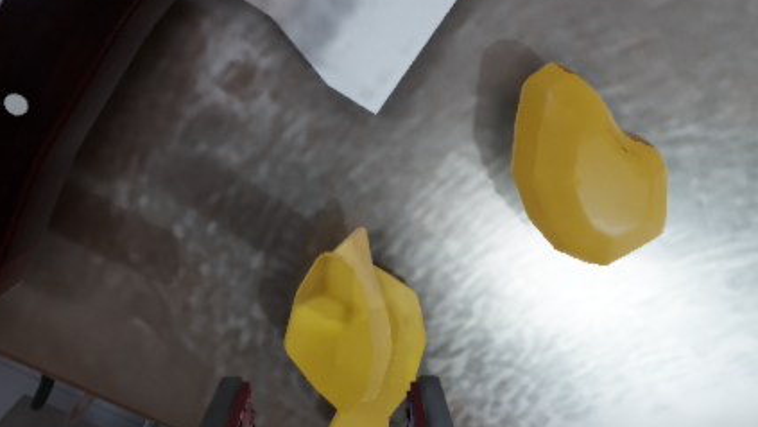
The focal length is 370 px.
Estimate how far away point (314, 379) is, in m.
0.120
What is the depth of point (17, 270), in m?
0.106
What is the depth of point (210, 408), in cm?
8.4
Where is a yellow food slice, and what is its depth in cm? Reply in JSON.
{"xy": [339, 357], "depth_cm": 11.9}
